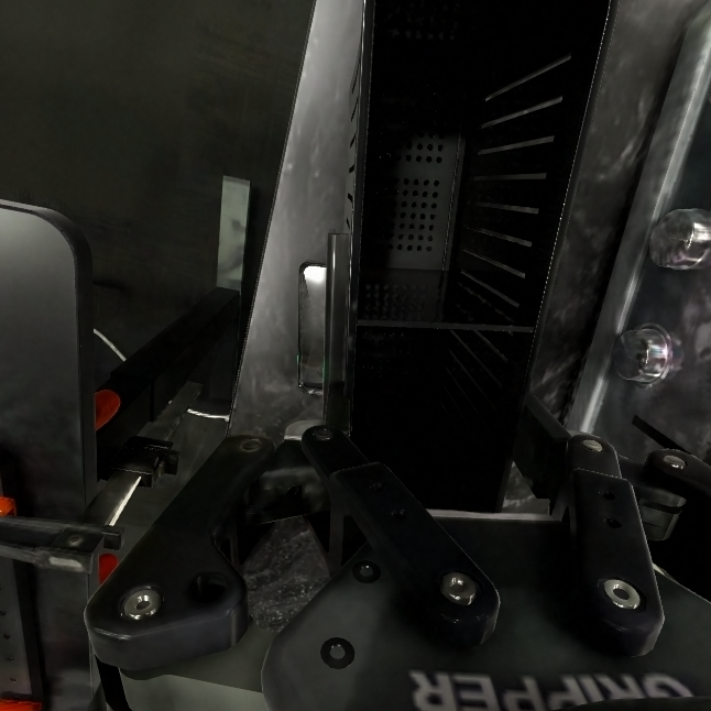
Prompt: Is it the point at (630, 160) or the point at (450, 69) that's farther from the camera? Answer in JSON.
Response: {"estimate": "point at (630, 160)"}

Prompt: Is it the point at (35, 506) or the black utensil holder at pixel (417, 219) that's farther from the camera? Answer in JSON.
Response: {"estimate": "point at (35, 506)"}

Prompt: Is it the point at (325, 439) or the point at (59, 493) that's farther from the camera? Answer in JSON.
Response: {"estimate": "point at (59, 493)"}

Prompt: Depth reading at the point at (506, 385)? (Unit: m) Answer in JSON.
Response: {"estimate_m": 0.157}

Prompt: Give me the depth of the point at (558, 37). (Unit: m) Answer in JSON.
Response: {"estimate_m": 0.133}

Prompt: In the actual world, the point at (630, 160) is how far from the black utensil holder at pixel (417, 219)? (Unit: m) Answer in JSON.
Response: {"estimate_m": 0.128}

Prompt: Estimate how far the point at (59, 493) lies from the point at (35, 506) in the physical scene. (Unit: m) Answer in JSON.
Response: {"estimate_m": 0.022}

